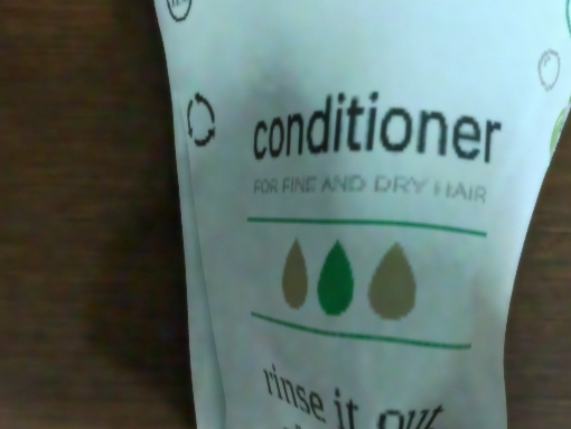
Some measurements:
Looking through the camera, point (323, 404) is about 8.0 cm away.
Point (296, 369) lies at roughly 8.3 cm from the camera.
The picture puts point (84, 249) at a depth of 11.9 cm.
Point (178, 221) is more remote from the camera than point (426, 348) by 4.4 cm.
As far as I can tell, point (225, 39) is 9.3 cm from the camera.
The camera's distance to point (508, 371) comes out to 11.9 cm.
